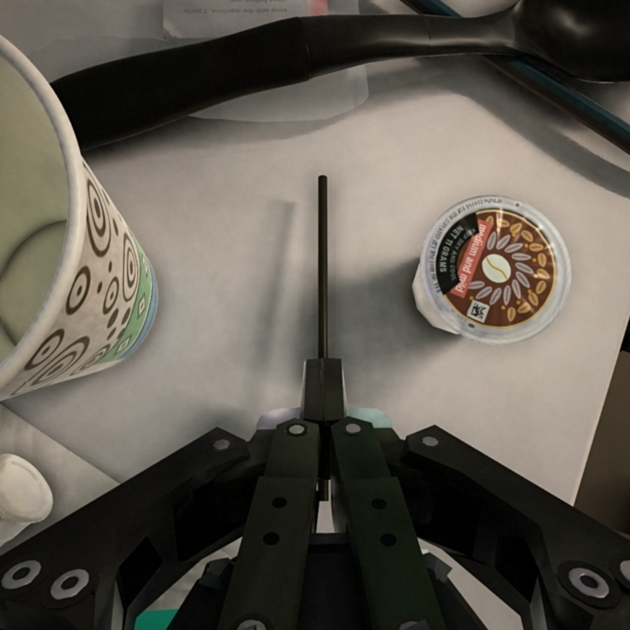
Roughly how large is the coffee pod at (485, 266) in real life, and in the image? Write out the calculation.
Actual size: about 5.0 cm
Opposite edges: (422, 245), (568, 294)
Size in the image = sqrt((568 - 422)^2 + (294 - 245)^2) = 154 px
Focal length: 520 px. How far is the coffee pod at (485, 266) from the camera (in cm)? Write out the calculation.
Depth = focal length * actual size / size in the image = 520 * 5.0 / 154 = 16.9 cm
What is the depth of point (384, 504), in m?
0.103
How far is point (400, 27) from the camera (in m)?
0.194
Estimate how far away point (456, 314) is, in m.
0.169
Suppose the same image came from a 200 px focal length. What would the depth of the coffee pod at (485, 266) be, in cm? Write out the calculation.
Depth = focal length * actual size / size in the image = 200 * 5.0 / 154 = 6.5 cm
